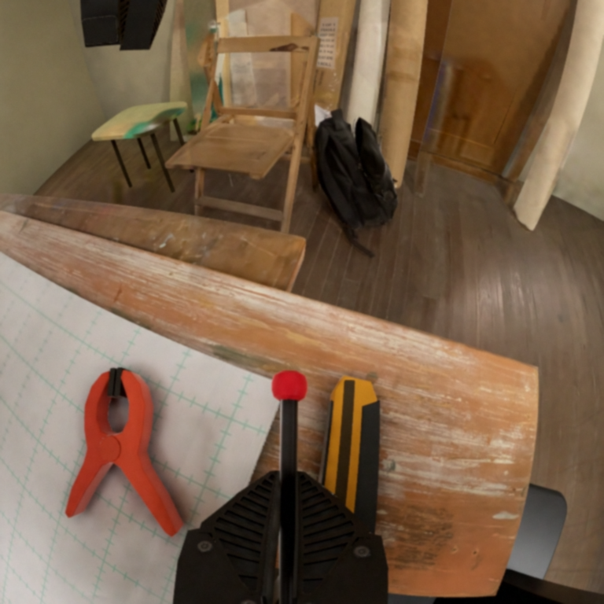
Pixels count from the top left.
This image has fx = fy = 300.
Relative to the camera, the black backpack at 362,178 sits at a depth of 110.9 centimetres.
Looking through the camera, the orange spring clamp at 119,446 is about 14.6 centimetres away.
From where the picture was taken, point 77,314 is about 21.6 centimetres away.
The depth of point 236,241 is 27.4 centimetres.
